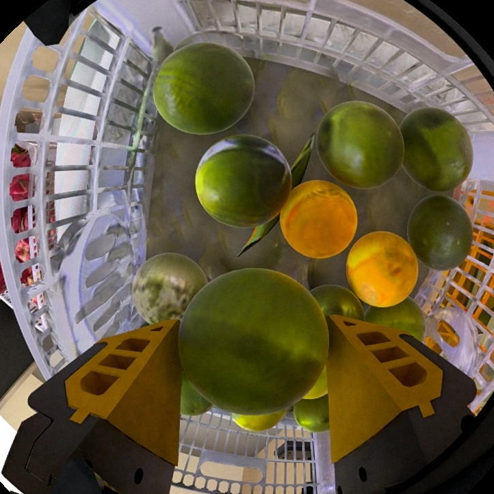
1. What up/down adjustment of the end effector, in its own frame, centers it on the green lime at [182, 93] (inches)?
4.0 in up
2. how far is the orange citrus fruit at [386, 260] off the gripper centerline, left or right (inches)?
3.4 in to the right
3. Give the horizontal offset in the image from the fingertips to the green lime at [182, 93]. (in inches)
1.4 in to the left
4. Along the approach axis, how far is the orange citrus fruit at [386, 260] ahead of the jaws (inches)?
1.6 in
